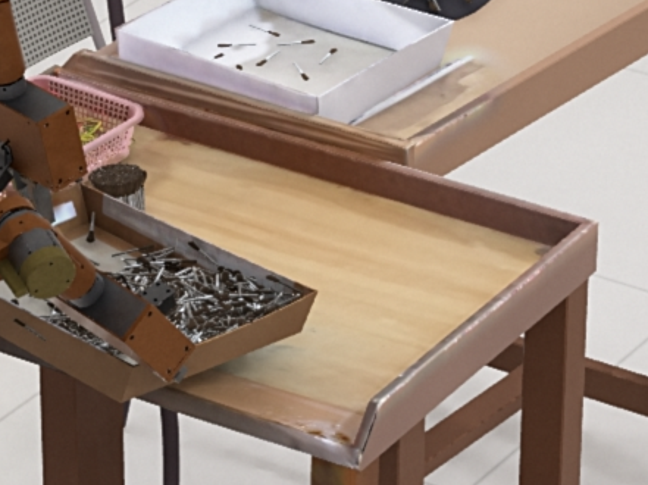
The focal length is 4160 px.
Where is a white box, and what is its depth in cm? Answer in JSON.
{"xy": [413, 37], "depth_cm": 472.1}
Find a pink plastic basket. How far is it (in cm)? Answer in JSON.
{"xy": [137, 116], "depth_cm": 450.0}
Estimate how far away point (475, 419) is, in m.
5.21
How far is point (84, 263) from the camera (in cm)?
382.3
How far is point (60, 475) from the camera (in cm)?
483.5
